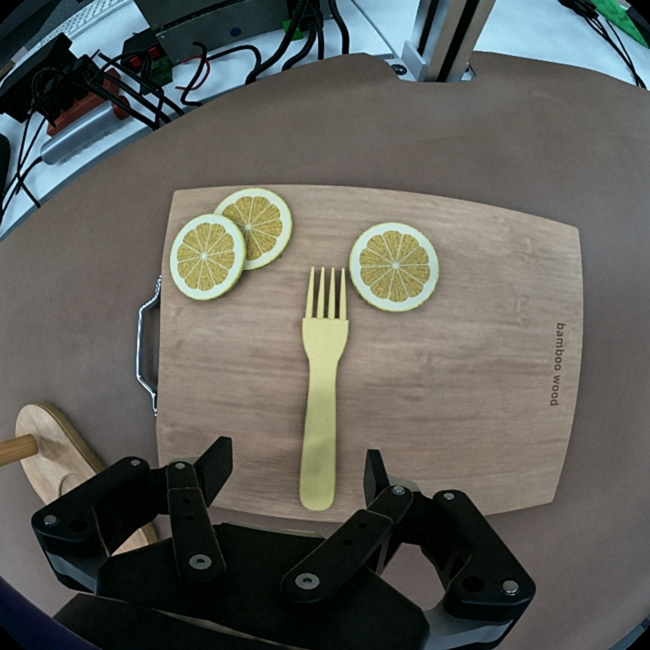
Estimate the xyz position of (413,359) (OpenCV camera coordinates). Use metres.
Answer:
(0.056, 0.022, 0.188)

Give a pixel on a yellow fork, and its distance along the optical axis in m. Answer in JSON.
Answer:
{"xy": [327, 332], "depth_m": 0.185}

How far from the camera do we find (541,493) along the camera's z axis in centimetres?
18.1

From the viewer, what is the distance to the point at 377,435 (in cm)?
18.7

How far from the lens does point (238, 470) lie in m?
0.190

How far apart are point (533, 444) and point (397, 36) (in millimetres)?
410

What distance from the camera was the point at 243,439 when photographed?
0.190 metres

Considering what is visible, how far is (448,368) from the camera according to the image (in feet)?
0.612

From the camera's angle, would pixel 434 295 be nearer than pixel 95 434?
Yes

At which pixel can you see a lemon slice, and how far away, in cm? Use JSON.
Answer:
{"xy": [381, 256], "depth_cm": 18.5}

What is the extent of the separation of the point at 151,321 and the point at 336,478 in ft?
0.593

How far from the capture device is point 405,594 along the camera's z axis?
0.201 metres

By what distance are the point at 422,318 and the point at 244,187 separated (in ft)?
0.493

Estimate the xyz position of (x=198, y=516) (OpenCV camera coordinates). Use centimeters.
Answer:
(-3.6, 5.4, 7.0)

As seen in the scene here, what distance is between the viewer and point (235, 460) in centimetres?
19.0

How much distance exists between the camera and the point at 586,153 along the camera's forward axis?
20.1cm

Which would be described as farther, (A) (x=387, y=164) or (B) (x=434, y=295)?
(A) (x=387, y=164)

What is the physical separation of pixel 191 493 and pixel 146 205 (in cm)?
23.2
